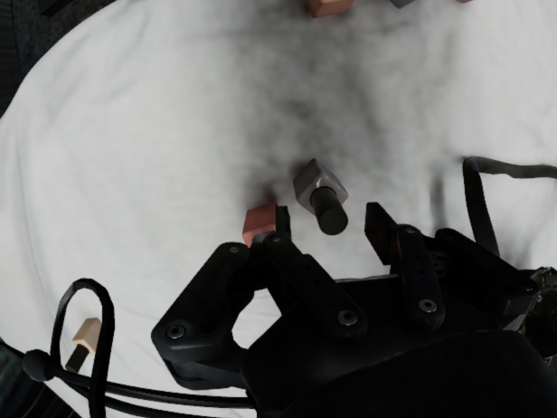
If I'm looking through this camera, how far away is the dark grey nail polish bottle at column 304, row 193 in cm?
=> 19.0 centimeters.
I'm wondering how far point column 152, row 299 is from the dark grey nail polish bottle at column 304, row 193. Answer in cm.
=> 20.5 centimeters.
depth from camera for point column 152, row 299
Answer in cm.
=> 27.8 centimeters.
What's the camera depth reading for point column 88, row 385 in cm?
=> 9.0 centimeters.
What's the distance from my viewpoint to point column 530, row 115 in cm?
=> 20.4 centimeters.
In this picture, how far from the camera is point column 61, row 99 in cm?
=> 19.1 centimeters.
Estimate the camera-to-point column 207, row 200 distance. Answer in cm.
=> 23.6 centimeters.
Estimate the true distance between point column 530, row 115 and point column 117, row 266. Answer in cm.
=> 45.4 centimeters.
